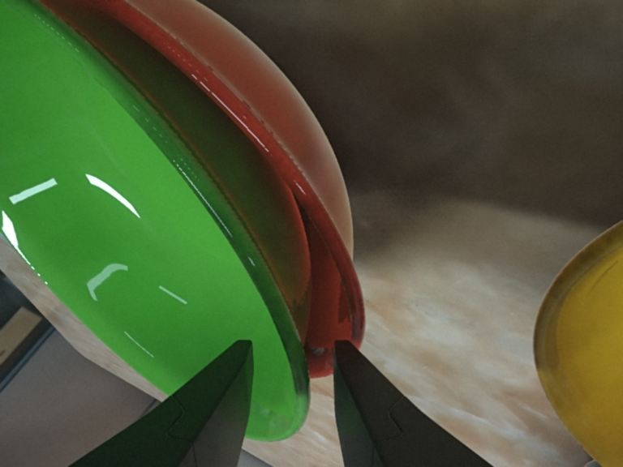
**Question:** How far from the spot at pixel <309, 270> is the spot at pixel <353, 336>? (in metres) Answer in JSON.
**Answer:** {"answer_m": 0.022}

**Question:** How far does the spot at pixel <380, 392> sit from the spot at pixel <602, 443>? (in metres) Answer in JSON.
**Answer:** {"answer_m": 0.076}

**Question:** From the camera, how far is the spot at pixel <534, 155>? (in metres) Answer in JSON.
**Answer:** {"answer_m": 0.157}

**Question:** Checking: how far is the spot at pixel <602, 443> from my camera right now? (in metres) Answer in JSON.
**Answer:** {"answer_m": 0.154}

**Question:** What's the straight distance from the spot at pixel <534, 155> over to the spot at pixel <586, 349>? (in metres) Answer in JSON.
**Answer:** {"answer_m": 0.052}

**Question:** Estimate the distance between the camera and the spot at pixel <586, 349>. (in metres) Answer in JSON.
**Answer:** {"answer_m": 0.142}

